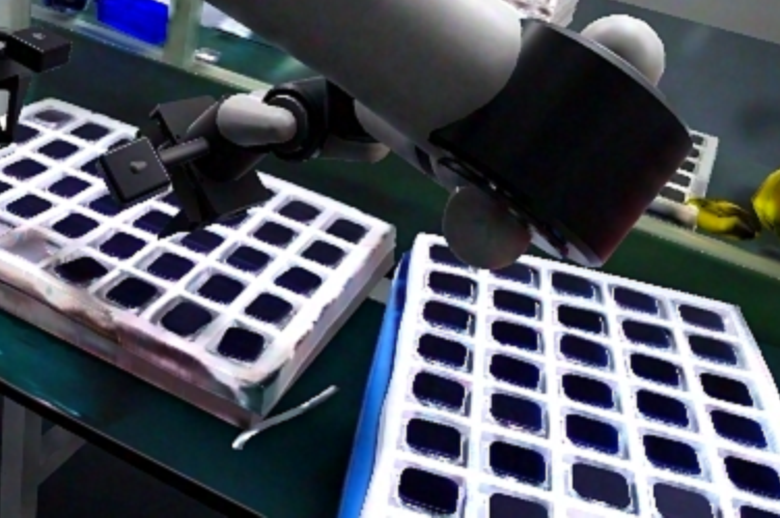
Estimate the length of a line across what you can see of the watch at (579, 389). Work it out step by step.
Real size ≈ 4.5 cm
Endpoints: (560, 384), (613, 398)
Size in pixels = √((613 - 560)² + (398 - 384)²) = 55 px
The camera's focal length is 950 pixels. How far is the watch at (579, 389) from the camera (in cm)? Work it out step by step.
Depth = focal length · real size / size in pixels = 950 · 4.5 / 55 = 77.7 cm
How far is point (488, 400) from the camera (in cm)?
77.5
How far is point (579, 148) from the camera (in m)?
0.338
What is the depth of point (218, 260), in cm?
94.6
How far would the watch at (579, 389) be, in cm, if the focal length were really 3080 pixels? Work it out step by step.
Depth = focal length · real size / size in pixels = 3080 · 4.5 / 55 = 252.0 cm
